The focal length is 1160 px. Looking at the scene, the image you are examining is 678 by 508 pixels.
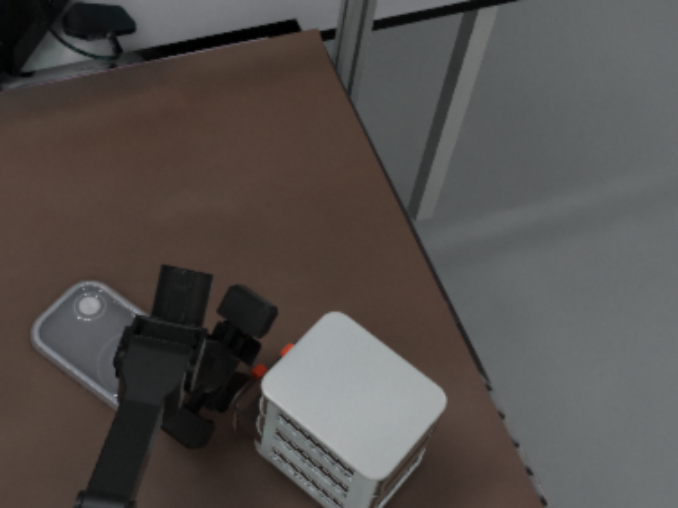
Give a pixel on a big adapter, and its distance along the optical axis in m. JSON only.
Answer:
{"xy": [17, 13], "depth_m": 1.629}

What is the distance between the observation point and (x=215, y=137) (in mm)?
1617

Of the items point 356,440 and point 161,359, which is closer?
point 161,359

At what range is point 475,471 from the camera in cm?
139.3

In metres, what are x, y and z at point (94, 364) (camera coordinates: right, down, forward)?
(-0.292, 0.132, 1.410)

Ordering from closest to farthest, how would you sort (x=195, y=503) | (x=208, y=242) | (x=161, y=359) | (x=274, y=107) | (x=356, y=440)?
(x=161, y=359) → (x=356, y=440) → (x=195, y=503) → (x=208, y=242) → (x=274, y=107)

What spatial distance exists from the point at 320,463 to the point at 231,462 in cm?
14.0

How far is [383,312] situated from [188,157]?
34.8 cm

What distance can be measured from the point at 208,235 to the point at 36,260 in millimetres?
217

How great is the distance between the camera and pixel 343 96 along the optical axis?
1.684 m

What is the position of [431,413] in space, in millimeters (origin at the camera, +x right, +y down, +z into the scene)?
(100, 171, 1256)

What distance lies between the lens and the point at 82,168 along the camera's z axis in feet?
5.129

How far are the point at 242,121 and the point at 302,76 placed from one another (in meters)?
0.124

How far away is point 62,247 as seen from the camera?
149.4 centimetres

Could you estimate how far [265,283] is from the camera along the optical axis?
1500mm

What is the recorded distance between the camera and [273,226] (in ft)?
5.081

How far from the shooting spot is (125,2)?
1750 millimetres
